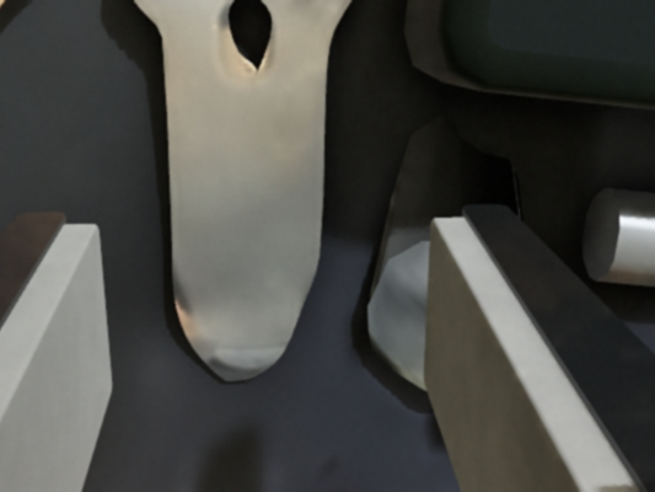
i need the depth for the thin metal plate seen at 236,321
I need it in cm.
About 13.9 centimeters.

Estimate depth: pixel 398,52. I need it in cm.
13.6 centimeters, roughly.

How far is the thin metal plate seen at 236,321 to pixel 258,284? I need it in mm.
That's roughly 7 millimeters.

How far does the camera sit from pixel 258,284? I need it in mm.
Around 138 millimeters.

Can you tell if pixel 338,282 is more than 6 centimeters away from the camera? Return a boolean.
True

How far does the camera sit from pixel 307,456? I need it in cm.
Its depth is about 14.9 centimeters.

